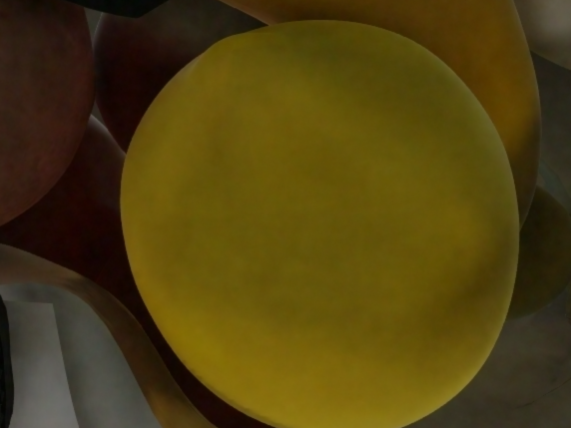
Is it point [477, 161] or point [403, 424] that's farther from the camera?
point [403, 424]
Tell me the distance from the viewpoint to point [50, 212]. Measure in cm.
15.2 centimetres
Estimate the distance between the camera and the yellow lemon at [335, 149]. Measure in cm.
7.6 centimetres
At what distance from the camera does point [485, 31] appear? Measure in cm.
11.5 centimetres
